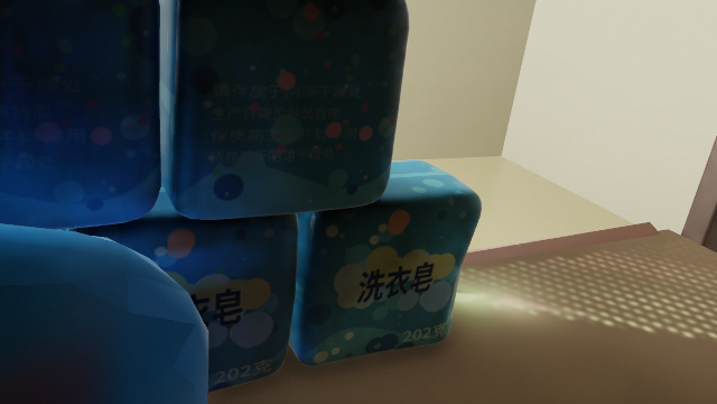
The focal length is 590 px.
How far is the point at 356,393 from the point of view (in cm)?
24.8

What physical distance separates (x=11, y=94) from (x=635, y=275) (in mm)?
364

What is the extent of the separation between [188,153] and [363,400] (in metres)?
0.127

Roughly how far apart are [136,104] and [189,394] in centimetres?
8.4

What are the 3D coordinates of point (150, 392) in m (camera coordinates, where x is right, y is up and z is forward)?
(-0.051, -0.047, 0.145)

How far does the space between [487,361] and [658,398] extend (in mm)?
77

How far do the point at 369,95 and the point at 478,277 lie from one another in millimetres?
187

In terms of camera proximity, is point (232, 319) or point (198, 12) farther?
point (232, 319)

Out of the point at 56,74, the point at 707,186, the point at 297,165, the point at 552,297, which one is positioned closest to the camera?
the point at 56,74

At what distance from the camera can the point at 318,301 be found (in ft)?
0.779

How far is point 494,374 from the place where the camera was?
27.1 cm

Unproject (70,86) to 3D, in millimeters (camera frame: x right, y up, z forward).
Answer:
(-79, 31, 162)

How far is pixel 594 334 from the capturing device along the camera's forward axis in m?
0.313

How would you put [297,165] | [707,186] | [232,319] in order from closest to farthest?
[297,165]
[232,319]
[707,186]

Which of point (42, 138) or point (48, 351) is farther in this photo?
point (42, 138)

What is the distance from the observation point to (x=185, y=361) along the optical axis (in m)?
0.157

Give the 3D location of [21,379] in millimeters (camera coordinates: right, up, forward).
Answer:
(-71, -37, 124)

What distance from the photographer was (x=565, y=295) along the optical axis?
34.9cm

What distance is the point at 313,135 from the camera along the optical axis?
19.9 centimetres

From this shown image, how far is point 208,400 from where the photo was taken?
23.4 centimetres

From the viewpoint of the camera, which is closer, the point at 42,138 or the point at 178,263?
the point at 42,138

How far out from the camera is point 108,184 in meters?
0.177

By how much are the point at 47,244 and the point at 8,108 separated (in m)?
0.045
